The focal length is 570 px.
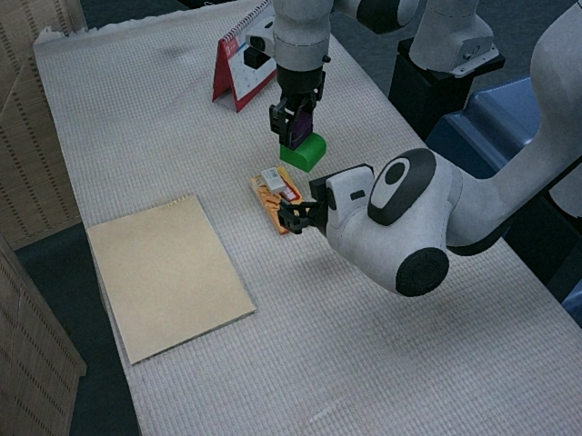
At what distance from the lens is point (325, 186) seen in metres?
0.777

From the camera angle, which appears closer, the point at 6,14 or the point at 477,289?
the point at 477,289

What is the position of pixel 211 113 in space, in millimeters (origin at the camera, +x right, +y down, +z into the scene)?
(-179, -234, 1273)

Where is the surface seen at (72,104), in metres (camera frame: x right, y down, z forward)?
(-0.494, -0.258, 1.278)

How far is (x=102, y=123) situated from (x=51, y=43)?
34.6 centimetres

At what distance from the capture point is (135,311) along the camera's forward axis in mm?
940

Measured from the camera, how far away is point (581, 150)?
0.635 metres

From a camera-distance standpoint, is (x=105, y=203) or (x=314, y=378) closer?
(x=314, y=378)

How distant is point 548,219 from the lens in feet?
3.744

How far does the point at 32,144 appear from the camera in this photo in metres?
1.607

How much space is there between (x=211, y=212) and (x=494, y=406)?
0.600m

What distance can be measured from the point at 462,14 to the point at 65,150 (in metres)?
0.907

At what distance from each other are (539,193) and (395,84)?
86.1cm

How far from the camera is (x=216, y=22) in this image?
4.906 ft

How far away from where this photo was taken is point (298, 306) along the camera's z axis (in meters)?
0.973

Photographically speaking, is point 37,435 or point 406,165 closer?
point 406,165

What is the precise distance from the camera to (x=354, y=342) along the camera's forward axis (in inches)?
36.71
